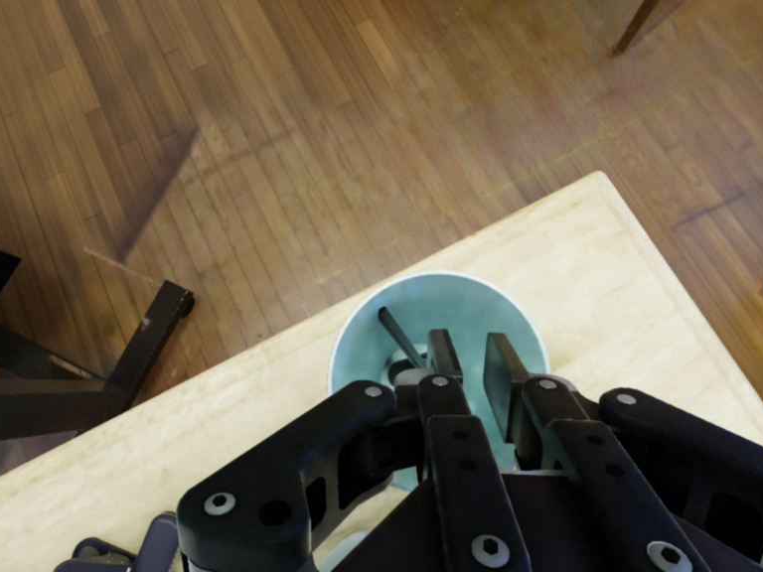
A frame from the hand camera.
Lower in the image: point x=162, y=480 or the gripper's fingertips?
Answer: point x=162, y=480
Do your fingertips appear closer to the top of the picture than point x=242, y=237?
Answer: no
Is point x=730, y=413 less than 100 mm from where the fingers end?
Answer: no
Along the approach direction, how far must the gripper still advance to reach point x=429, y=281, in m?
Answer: 0.038 m
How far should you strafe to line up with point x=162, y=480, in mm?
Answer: left by 175 mm
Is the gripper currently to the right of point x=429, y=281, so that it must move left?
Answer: yes
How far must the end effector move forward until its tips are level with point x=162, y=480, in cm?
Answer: 9.0 cm
